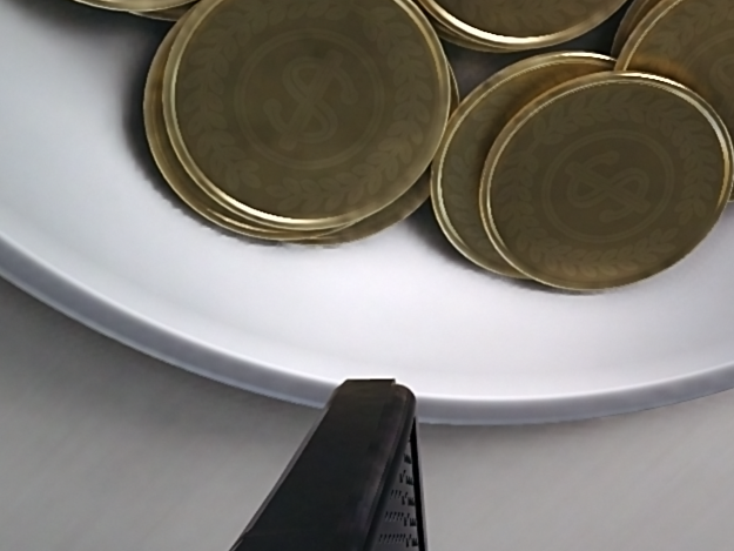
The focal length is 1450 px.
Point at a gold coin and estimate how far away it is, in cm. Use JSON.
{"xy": [620, 208], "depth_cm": 19.2}
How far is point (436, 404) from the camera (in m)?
0.19
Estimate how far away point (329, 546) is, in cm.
9.9
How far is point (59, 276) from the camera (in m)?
0.17
